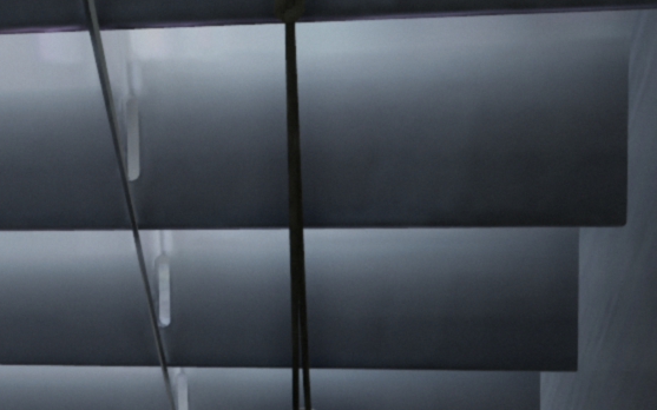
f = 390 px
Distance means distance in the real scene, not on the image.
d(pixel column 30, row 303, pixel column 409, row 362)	4.3 inches
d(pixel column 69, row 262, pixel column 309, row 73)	3.3 inches
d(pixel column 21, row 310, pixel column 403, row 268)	4.3 inches
